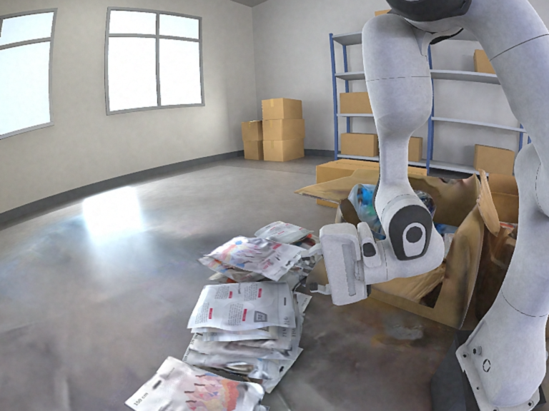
Estimate the camera's range to pixel (449, 215). 43 inches
At what distance from the camera does pixel (432, 43) appear? 12 inches
What's the range from the camera to pixel (517, 277)? 9 inches
Estimate depth: pixel (528, 107). 7 inches
Report the point-to-point distance between pixel (432, 43) and pixel (517, 277). 16 inches
Can you estimate how far pixel (354, 183) is from pixel (494, 279)? 25 inches
I want the depth gap: how far behind pixel (494, 279) is pixel (354, 183)? 18 inches
